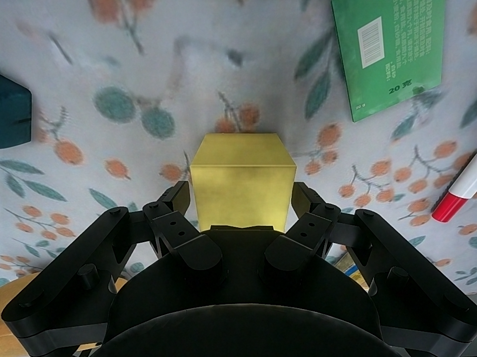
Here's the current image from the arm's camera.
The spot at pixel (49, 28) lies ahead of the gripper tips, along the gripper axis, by 0.026 meters.
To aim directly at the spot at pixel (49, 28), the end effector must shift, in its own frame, up.
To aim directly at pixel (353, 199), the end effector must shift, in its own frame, down.
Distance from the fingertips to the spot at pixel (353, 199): 0.152 meters.
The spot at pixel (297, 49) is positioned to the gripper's right.
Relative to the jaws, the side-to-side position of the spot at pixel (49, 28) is 0.143 meters left.
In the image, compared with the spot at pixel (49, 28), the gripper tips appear lower.
